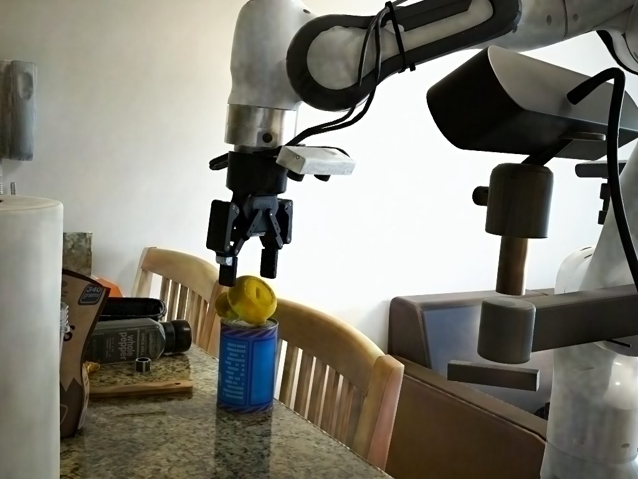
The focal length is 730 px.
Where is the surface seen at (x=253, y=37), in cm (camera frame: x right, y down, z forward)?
(-7.5, -23.4, 84.7)

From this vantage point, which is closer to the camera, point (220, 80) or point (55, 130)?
point (55, 130)

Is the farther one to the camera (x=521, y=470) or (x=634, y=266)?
(x=521, y=470)

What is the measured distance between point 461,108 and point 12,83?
57.83 inches

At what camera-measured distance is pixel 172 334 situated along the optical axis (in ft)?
3.731

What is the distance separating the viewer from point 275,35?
0.845 metres

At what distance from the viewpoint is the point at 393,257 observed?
2249 millimetres

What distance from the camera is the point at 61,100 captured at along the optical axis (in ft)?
5.483

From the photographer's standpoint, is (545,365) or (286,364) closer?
(286,364)

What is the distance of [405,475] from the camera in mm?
2062

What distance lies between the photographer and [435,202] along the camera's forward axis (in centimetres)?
230.6

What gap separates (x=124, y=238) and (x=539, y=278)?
1514 mm

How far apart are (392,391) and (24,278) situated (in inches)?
20.84

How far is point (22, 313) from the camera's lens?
58.3 centimetres

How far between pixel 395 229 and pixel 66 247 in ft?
3.219

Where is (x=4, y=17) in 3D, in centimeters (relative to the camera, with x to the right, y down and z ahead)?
(-68.2, -48.1, 158.3)

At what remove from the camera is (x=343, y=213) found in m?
2.128

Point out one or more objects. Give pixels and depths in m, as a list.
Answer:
- blue can [249, 358]: 0.914 m
- wooden chair [358, 370]: 1.023 m
- wooden spoon [147, 391]: 0.965 m
- yellow rubber duck [235, 303]: 0.905 m
